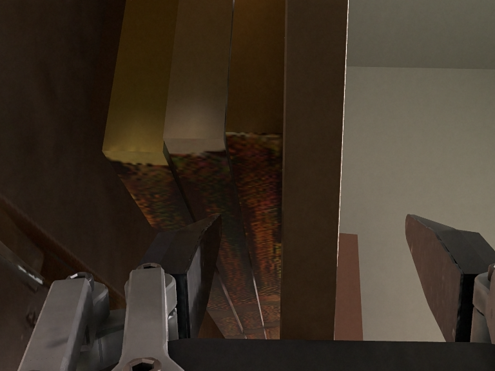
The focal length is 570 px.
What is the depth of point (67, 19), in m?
0.347
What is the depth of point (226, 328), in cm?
53.4
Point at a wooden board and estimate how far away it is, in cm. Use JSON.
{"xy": [310, 251], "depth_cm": 14.1}
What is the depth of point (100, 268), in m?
0.415
